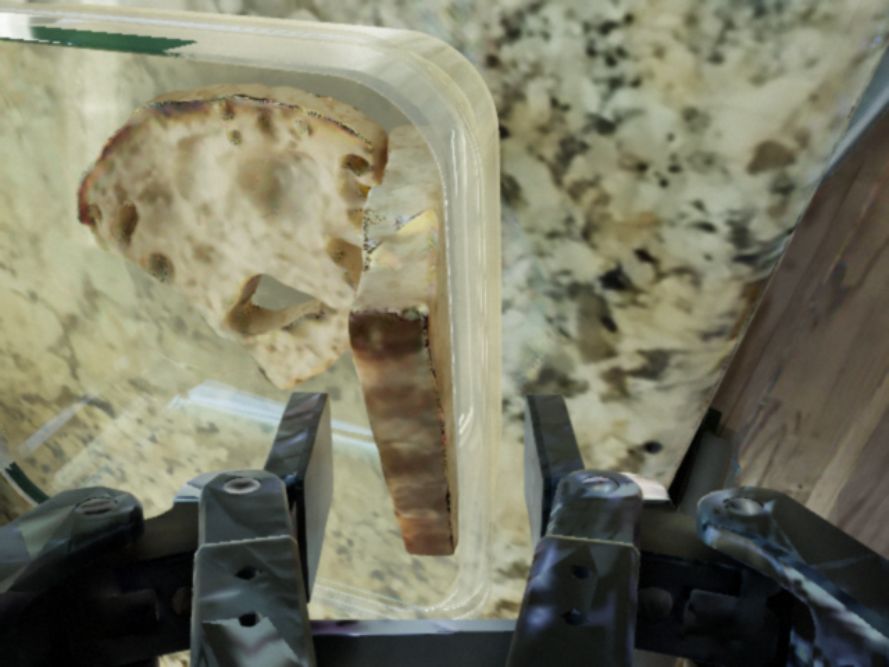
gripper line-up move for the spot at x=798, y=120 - 0.08 metres right; 0.05 metres up
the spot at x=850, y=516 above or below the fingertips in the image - below
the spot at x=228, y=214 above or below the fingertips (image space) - above
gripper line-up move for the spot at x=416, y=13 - 0.00 metres left; 0.08 metres up
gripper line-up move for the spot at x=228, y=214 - 0.06 metres left; 0.02 metres up
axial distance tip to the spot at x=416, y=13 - 0.08 metres
